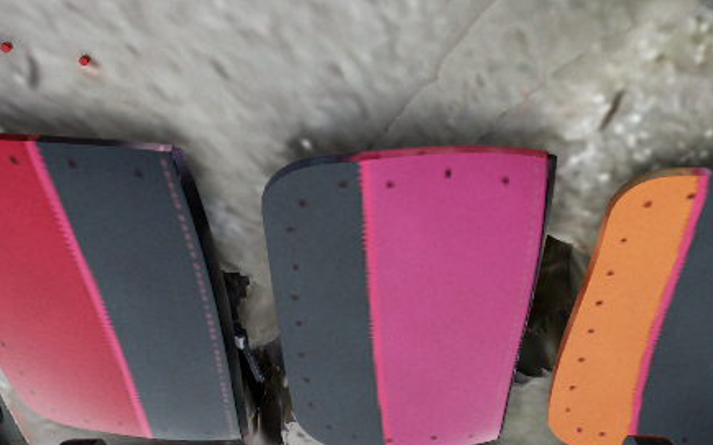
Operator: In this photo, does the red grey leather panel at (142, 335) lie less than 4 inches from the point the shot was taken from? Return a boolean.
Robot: false
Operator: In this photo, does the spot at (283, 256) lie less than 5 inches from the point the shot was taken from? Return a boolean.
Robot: false
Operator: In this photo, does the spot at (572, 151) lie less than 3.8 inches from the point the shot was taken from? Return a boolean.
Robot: false
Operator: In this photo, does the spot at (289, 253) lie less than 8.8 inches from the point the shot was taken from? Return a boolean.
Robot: true
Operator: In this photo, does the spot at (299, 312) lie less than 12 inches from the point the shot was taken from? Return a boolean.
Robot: true
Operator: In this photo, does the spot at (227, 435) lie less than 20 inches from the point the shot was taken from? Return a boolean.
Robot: true
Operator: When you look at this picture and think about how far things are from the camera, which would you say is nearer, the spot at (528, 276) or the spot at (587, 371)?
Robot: the spot at (528, 276)
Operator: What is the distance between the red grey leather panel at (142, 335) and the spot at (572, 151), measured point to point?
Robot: 5.0 inches
